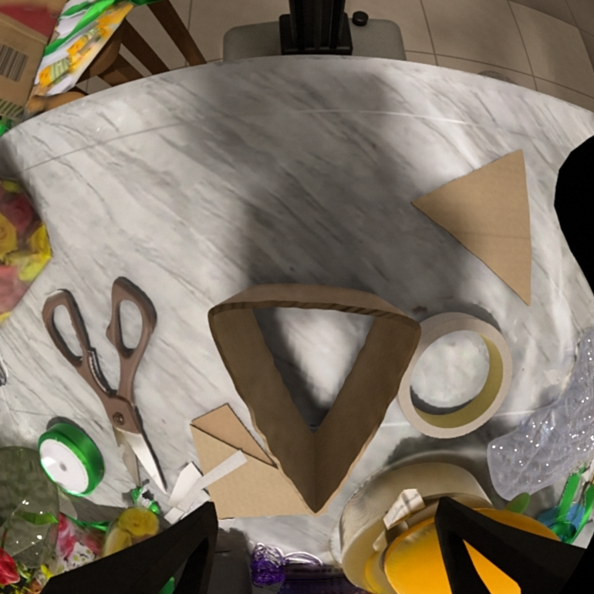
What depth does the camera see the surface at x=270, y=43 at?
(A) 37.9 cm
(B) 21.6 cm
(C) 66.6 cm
C
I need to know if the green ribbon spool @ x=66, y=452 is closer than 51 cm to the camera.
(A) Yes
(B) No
A
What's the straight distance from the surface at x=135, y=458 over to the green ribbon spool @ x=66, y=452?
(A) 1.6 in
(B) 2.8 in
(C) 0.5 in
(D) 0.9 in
B
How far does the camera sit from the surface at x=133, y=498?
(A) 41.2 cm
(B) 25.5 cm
B
